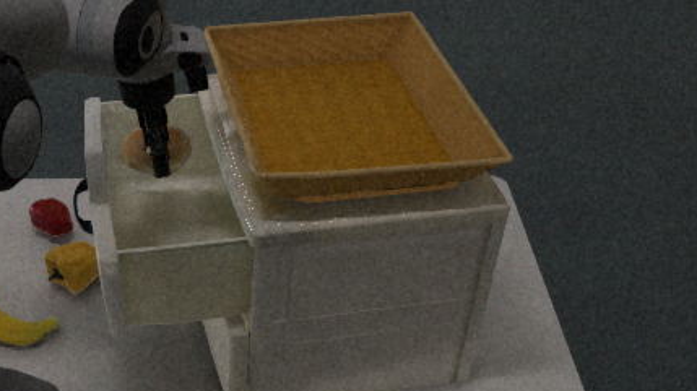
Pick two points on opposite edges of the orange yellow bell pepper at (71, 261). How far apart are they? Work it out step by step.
Actual size ≈ 8.2 cm
Edges: (68, 245), (77, 293)
Size in the image = sqrt((77 - 68)^2 + (293 - 245)^2) = 49 px
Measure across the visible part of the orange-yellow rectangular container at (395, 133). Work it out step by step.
Actual size ≈ 33.5 cm
Edges: (232, 117), (469, 93)
Size in the image = sqrt((469 - 232)^2 + (117 - 93)^2) = 238 px
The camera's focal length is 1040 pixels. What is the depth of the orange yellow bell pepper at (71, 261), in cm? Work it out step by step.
Distance from the camera = focal length * actual size / size in the image = 1040 * 8.2 / 49 = 174.0 cm
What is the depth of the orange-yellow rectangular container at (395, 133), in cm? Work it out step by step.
Distance from the camera = focal length * actual size / size in the image = 1040 * 33.5 / 238 = 146.4 cm
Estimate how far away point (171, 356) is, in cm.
160.7
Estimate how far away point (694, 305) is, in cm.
282.4
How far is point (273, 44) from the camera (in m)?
1.573
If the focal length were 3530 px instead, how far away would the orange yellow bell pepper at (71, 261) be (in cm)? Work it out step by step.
Distance from the camera = focal length * actual size / size in the image = 3530 * 8.2 / 49 = 590.7 cm
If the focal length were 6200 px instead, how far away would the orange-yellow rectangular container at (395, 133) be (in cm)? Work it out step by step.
Distance from the camera = focal length * actual size / size in the image = 6200 * 33.5 / 238 = 872.7 cm
